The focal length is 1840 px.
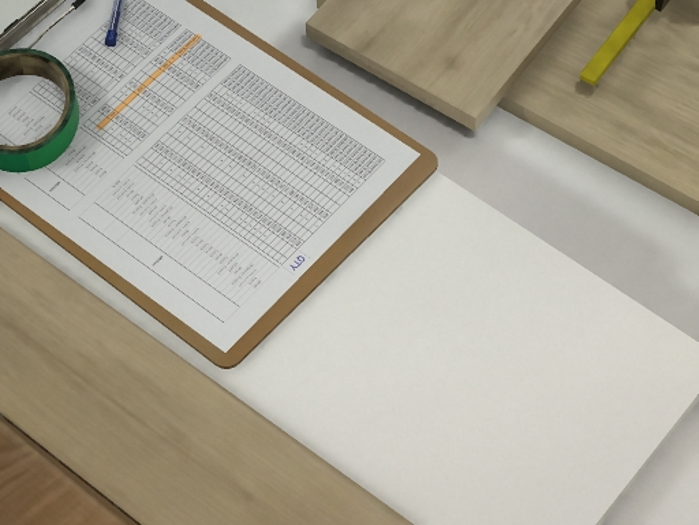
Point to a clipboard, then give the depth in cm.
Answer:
(216, 211), 128.9 cm

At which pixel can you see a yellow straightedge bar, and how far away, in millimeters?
(600, 60), 1479 millimeters

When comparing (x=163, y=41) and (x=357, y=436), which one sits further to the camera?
(x=163, y=41)

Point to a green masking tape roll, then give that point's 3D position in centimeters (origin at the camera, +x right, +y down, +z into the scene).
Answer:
(47, 66), at (-22.0, -14.2, 133.7)

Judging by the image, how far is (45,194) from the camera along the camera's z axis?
129.9cm

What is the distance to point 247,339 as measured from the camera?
1.235 metres

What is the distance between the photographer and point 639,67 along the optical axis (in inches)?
59.72

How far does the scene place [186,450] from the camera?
3.861 feet

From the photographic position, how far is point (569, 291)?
1.256 m

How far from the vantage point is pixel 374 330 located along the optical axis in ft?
4.076

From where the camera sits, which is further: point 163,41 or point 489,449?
point 163,41

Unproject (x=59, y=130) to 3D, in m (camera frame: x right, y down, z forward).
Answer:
(-0.205, -0.093, 1.301)

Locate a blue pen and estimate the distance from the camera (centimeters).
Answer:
(112,22), 137.1 centimeters

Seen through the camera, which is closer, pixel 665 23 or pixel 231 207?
pixel 231 207

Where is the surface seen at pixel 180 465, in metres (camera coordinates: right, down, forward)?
(-0.107, 0.129, 1.171)

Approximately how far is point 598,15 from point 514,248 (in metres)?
0.349

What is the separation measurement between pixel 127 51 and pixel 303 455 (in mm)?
366

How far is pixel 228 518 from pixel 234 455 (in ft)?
0.143

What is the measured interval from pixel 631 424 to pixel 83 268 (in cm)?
38.8

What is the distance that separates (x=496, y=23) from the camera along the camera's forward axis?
1.520m

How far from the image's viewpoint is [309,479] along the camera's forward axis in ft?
3.821
